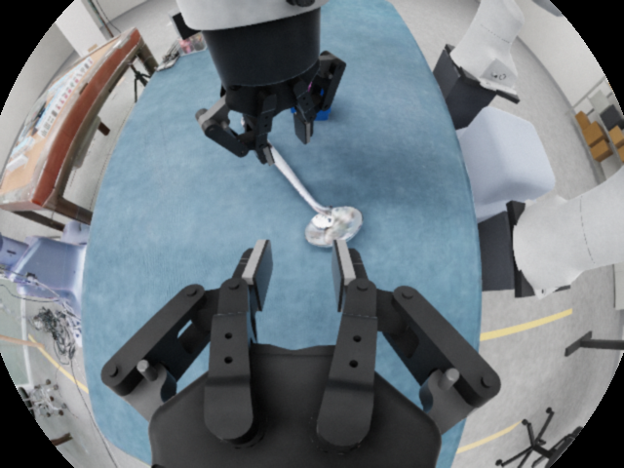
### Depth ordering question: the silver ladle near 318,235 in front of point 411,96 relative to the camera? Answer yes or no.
Yes.

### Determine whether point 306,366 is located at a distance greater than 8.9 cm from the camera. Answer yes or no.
No.

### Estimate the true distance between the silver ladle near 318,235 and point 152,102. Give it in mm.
From the silver ladle near 318,235 to point 152,102 it is 492 mm.

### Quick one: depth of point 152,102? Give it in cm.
The camera is separated from point 152,102 by 38.1 cm.

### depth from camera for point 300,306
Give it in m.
Measured from the camera, point 300,306 is 0.280 m away.

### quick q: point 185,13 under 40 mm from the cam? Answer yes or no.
No.

